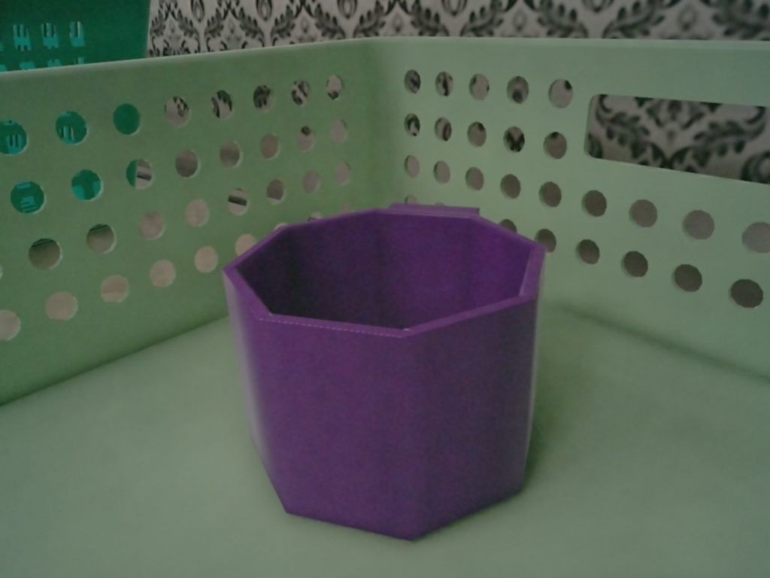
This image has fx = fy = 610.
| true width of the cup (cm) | 5.8 |
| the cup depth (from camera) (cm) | 9.9 |
